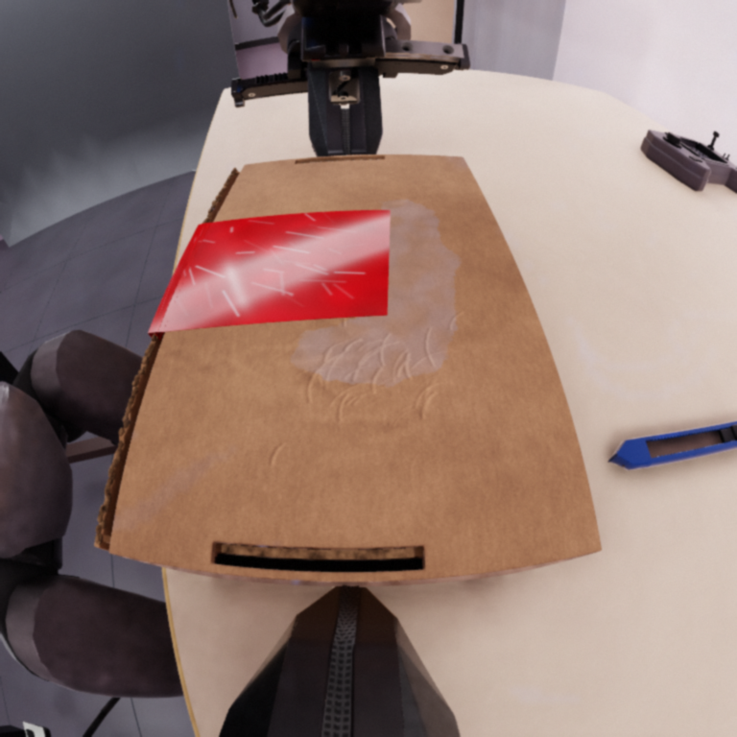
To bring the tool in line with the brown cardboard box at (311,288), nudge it left.
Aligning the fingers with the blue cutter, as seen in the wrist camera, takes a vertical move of 1.6 centimeters up.
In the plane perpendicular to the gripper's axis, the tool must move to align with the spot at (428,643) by 2.2 centimeters to the right and 3.1 centimeters down.
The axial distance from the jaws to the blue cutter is 4.3 centimeters.
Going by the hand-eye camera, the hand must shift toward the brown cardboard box up.
